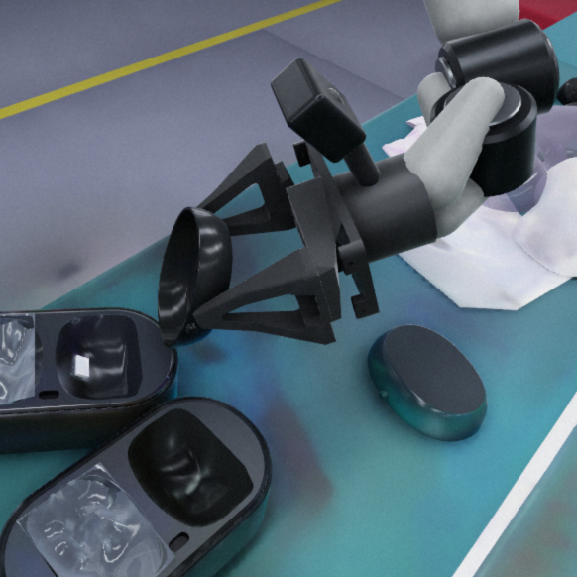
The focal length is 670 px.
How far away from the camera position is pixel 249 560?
0.421m

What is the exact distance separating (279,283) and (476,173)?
14.5 centimetres

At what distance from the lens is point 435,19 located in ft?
1.512

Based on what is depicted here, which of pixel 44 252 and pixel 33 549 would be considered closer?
pixel 33 549

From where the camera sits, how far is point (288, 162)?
206.9 centimetres

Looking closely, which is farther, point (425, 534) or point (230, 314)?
point (425, 534)

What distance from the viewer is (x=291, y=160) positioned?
2080mm

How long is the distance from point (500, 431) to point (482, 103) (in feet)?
0.832

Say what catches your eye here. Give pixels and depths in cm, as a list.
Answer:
- black holder [167,517]: 38.2 cm
- black oval shell [187,270]: 45.8 cm

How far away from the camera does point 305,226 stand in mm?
375

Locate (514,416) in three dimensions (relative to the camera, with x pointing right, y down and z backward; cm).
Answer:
(16.1, 9.2, -54.8)

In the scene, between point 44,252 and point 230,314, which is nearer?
point 230,314

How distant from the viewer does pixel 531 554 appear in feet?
1.546

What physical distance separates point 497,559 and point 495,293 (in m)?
0.248

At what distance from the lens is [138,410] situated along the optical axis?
42.9 cm

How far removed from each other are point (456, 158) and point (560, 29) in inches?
36.20

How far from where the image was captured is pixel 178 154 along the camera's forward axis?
1983mm

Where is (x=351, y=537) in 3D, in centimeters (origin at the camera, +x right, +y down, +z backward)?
(3.4, 15.2, -44.8)
